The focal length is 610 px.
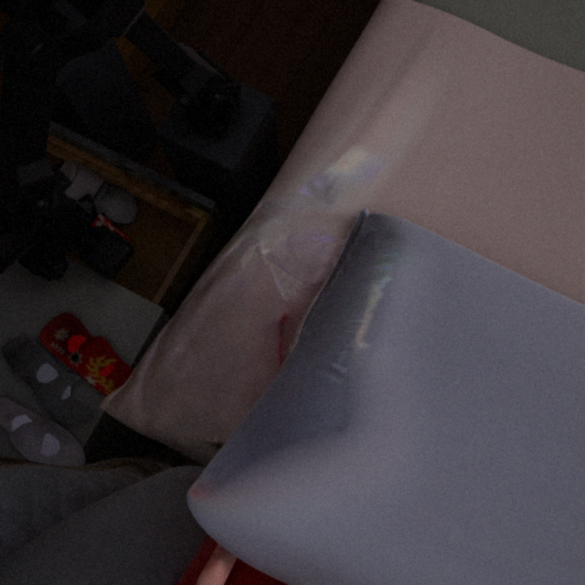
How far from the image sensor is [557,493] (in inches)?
13.41

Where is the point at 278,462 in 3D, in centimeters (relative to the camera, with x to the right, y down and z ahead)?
(-0.7, 8.5, 30.5)

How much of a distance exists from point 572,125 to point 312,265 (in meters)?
0.409

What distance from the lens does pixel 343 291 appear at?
0.561 metres

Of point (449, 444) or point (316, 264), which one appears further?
point (316, 264)

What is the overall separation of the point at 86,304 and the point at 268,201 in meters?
0.317

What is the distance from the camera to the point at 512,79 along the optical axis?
84.7cm

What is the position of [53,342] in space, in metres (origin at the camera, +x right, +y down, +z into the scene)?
(-0.346, 0.072, 0.880)

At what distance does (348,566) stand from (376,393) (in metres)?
0.109

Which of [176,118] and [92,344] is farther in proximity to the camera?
[176,118]

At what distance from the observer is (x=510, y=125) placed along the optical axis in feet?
2.720

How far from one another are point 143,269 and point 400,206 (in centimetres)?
47.0

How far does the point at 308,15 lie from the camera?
4.893ft

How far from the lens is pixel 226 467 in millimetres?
307

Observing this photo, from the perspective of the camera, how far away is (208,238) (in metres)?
1.044

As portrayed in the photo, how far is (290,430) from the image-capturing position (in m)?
0.325

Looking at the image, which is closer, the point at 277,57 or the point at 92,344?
the point at 92,344
